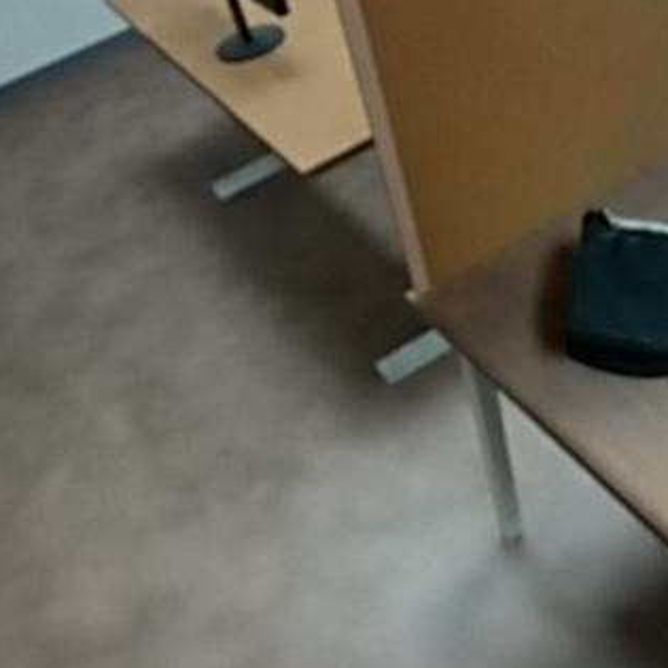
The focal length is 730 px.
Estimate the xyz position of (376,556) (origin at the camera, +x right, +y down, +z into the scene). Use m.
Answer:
(0.104, 0.559, 1.763)

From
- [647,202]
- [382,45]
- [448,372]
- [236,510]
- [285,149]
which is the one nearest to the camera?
[382,45]

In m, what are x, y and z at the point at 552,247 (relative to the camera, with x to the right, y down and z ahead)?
(0.375, -0.140, 1.263)

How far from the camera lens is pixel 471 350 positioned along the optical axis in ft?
3.729

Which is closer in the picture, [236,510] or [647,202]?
[647,202]

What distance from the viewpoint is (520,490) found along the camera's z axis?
177.7 cm

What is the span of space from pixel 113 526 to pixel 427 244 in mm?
1357

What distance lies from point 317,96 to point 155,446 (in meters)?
1.097

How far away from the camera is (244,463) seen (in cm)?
213.4

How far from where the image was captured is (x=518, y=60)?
1.138 m

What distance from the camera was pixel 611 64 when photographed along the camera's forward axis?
121.6 cm

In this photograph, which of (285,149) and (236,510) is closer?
(285,149)

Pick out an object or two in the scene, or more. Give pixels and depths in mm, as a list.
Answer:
- black folded clothes (647,329): 975 mm

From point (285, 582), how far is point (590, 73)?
1.290m

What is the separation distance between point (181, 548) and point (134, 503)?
0.816ft

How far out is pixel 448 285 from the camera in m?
1.268

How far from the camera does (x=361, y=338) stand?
2386 mm

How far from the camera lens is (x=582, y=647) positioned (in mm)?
1428
